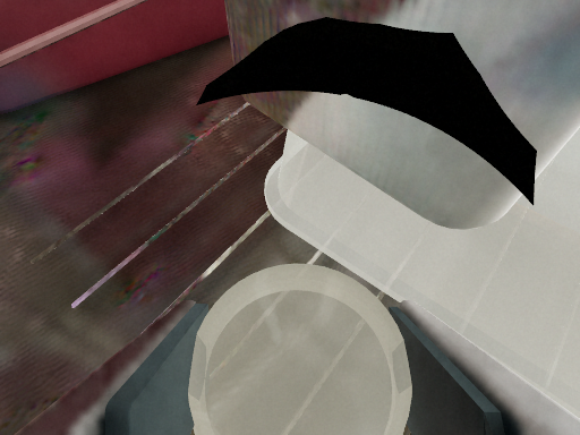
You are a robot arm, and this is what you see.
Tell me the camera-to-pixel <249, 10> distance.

3.3 in

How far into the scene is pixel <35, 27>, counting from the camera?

7.6 in

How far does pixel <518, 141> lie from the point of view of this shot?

0.6 in

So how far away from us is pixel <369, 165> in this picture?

3.4 in

